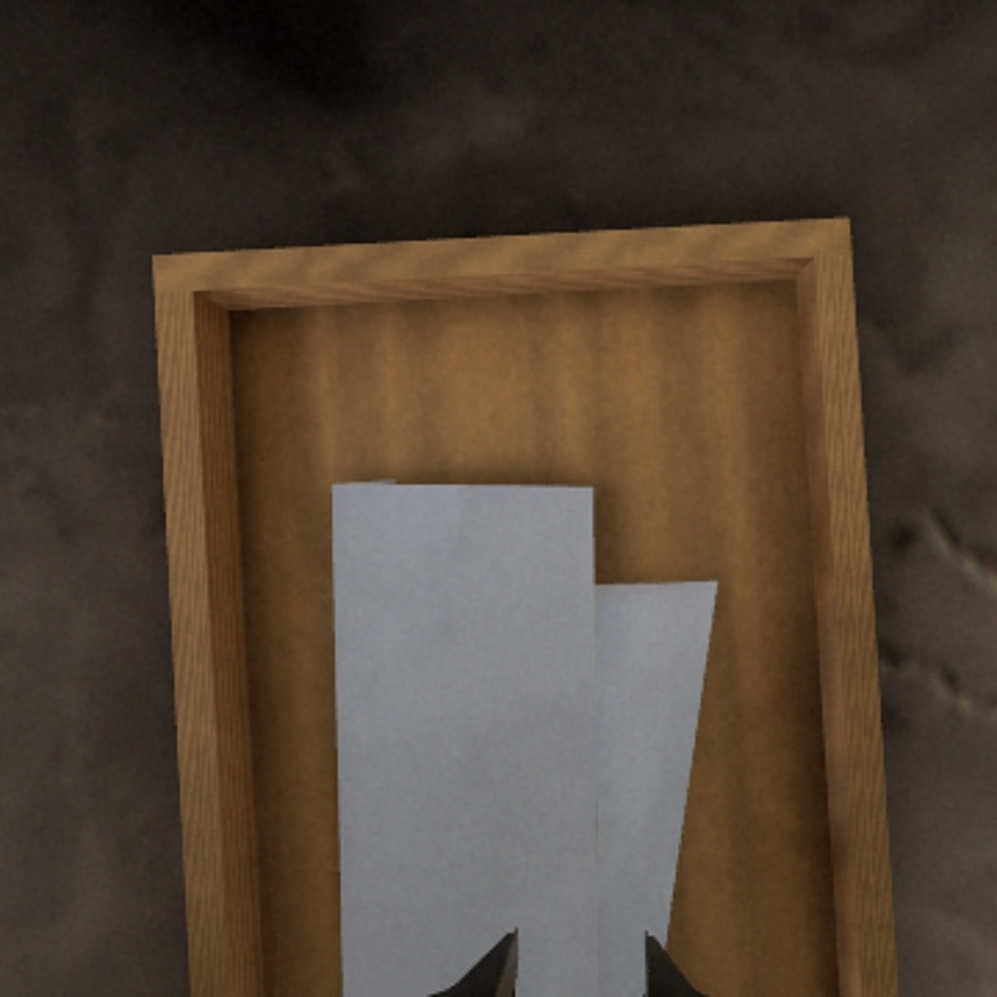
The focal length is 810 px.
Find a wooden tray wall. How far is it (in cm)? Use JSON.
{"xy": [452, 278], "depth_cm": 17.6}
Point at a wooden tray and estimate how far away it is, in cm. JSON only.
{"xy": [621, 369], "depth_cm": 19.1}
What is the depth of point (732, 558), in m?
0.191
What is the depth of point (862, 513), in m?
0.174
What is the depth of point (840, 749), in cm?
17.7
